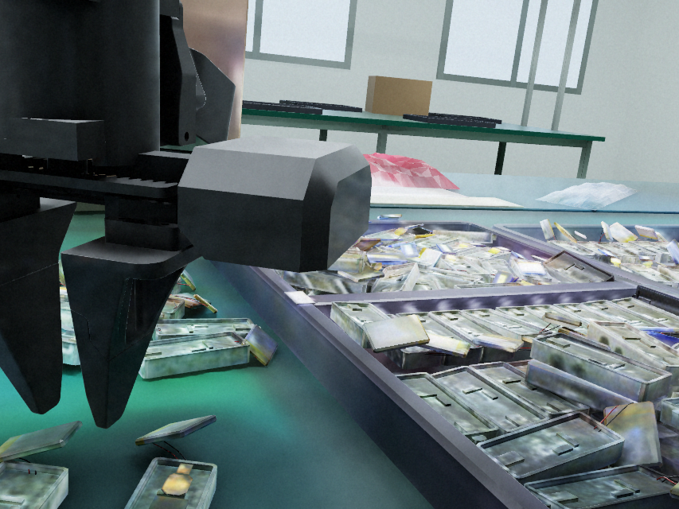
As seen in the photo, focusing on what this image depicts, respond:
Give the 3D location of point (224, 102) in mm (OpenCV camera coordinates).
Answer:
(-45, -60, 261)

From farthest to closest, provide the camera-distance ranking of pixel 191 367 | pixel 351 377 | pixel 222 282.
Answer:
pixel 222 282 → pixel 191 367 → pixel 351 377

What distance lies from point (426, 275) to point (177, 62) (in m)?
0.332

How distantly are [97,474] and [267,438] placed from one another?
2.93 inches

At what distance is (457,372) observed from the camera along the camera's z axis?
13.44 inches

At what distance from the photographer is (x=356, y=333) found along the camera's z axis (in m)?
0.353

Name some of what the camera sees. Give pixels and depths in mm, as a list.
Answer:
- white plastic bag [604,191]: 1255 mm

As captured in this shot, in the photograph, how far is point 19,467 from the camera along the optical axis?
0.800 ft

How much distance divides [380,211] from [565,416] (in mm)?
628

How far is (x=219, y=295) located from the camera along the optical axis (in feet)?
1.592

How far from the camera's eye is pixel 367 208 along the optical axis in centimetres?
21.1

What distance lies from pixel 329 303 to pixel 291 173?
0.804 feet

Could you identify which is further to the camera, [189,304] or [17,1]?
[189,304]

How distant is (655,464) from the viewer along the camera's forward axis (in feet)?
0.882

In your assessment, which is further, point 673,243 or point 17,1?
point 673,243

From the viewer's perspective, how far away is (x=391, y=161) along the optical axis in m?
1.260

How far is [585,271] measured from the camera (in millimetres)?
552

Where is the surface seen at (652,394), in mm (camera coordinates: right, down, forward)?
(138, 62, 299)
